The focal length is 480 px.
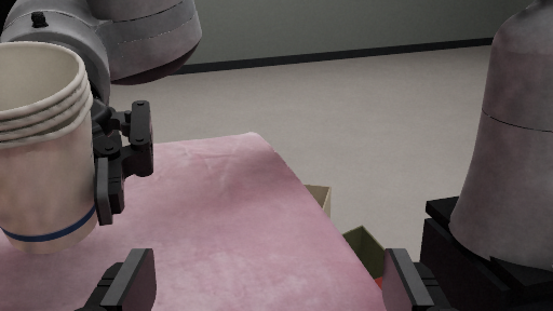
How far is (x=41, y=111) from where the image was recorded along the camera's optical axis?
0.709 ft

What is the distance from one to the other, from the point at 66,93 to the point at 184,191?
44.6 centimetres

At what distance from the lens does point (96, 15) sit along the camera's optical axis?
1.427ft

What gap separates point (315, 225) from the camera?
0.574 m

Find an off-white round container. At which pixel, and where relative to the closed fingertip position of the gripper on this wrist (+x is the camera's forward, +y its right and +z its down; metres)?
(64, 117), offset (0.038, -0.096, -0.059)

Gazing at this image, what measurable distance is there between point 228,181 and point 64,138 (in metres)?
0.458

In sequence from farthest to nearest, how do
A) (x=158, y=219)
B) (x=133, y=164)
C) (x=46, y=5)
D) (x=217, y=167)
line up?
(x=217, y=167) → (x=158, y=219) → (x=46, y=5) → (x=133, y=164)

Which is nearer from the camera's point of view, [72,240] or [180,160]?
[72,240]

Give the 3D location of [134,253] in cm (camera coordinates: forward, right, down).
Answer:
(17.1, -5.0, 3.5)

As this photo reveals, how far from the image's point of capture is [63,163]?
0.238m

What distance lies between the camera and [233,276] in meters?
0.486

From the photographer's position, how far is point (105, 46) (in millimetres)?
429

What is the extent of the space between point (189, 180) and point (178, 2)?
1.012 feet

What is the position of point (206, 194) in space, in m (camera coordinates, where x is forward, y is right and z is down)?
(0.649, -0.094, 0.053)

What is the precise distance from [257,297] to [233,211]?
0.552 feet

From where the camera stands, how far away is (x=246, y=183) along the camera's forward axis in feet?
2.231

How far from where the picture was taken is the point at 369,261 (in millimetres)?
1227

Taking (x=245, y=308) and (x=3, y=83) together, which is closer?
(x=3, y=83)
